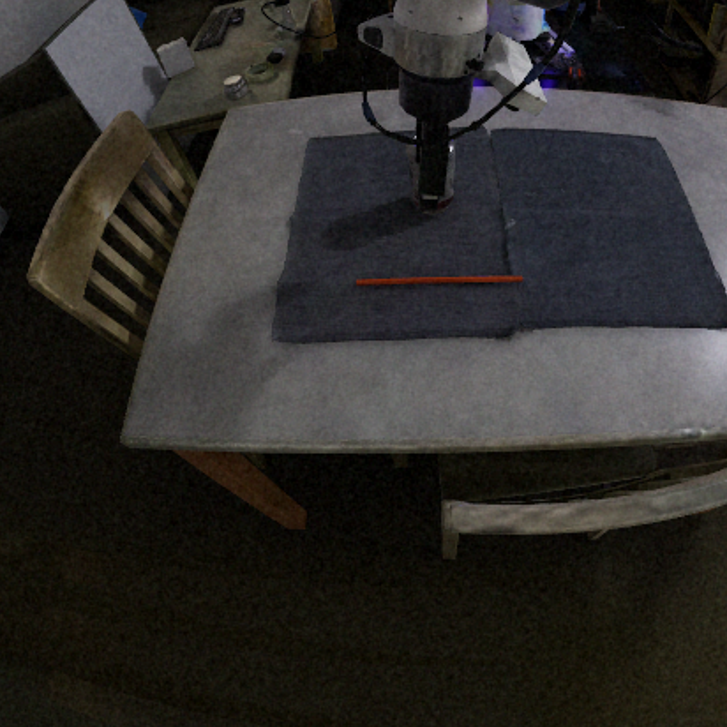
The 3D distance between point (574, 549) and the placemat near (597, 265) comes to 819 millimetres.
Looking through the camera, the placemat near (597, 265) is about 669 millimetres away.
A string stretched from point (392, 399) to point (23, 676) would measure 1566 millimetres.
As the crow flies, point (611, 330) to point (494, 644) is 869 millimetres.
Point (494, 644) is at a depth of 1088 millimetres.
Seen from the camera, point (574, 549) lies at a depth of 1167 millimetres.
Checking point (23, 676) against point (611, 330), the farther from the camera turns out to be point (23, 676).
